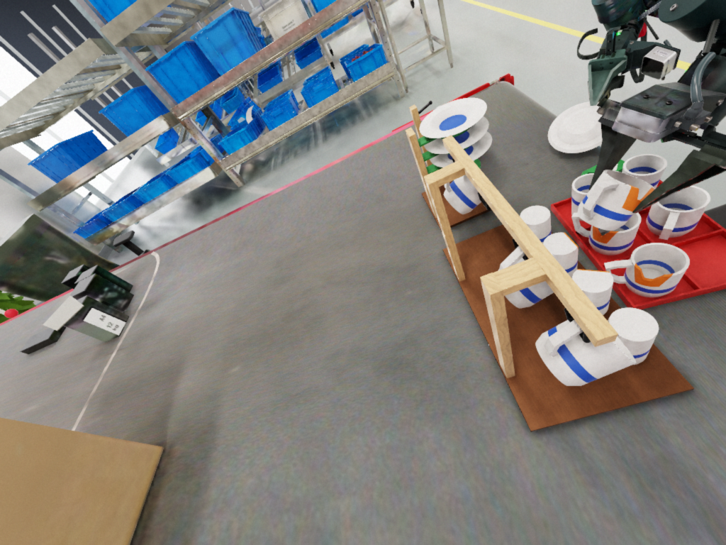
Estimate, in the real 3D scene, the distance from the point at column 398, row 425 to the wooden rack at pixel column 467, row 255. 33.3 centimeters.
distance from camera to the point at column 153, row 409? 71.2 centimeters.
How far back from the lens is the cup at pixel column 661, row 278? 38.0 centimeters.
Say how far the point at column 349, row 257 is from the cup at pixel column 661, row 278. 54.9 centimeters.
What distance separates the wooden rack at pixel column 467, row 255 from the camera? 58.3 centimeters.
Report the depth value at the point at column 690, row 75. 29.9 centimeters.
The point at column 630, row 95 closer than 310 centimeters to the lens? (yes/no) Yes.
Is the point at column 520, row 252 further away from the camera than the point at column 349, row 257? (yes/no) No.
